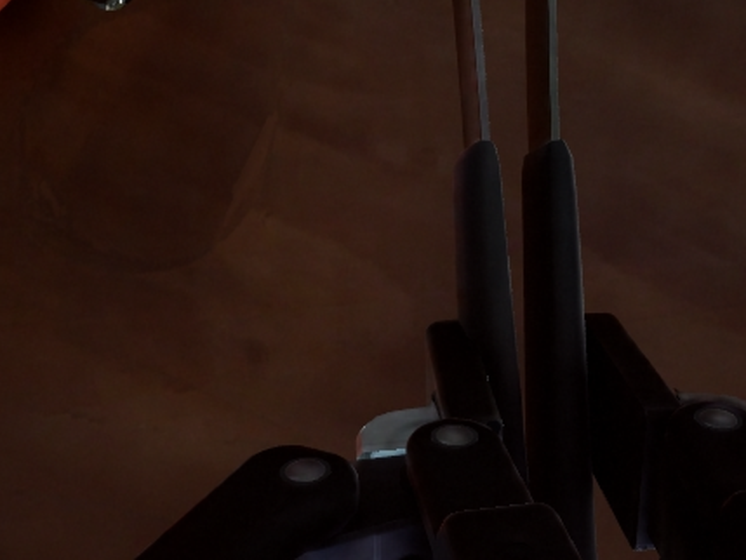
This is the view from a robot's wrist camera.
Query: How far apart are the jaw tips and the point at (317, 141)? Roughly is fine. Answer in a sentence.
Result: The distance from the fingertips to the point at (317, 141) is 12 cm.
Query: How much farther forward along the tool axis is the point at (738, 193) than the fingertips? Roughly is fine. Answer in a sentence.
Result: Moving straight along its axis, the tool tip reaches the level of the point at (738, 193) after 12 cm.
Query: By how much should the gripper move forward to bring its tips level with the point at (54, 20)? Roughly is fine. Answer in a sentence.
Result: Ignoring sideways offset, the point at (54, 20) is ahead of the fingertips along the approach axis by 13 cm.
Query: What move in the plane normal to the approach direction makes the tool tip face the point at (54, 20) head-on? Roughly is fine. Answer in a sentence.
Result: In the wrist camera view, aligning the jaws with the point at (54, 20) takes a move of 10 cm to the left and 4 cm up.
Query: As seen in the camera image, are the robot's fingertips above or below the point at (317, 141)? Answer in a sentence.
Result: In the camera image, the robot's fingertips are below the point at (317, 141).
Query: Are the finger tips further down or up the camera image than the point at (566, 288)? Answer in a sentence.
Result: In the camera image, the finger tips appear further down.
